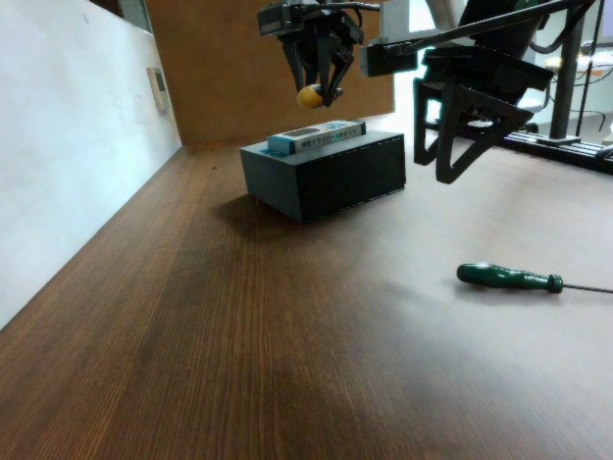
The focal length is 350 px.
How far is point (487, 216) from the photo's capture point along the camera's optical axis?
42.3 cm

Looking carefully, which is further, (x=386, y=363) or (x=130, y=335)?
(x=130, y=335)

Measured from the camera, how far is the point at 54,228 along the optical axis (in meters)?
0.43

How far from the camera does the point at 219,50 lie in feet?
3.78

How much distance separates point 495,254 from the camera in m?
0.34

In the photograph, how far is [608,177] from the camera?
0.49 meters

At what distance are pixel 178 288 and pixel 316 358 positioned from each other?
17.6 centimetres

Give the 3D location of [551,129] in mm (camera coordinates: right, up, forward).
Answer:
(414, 170, 596)

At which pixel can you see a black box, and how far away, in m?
(353, 163), 0.477 m

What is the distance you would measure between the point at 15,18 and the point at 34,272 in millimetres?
314

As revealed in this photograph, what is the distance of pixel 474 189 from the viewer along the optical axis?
0.51m

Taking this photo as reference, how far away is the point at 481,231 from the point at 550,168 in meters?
0.27

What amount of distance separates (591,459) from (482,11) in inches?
11.26

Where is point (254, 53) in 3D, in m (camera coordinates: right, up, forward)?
(-0.182, 0.613, 1.178)

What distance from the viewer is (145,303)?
339mm

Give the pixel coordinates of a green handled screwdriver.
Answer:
(484,272)

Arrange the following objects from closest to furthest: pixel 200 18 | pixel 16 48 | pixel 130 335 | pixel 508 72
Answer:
1. pixel 508 72
2. pixel 130 335
3. pixel 16 48
4. pixel 200 18

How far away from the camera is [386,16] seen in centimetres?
25.1

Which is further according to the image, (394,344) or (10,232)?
(10,232)
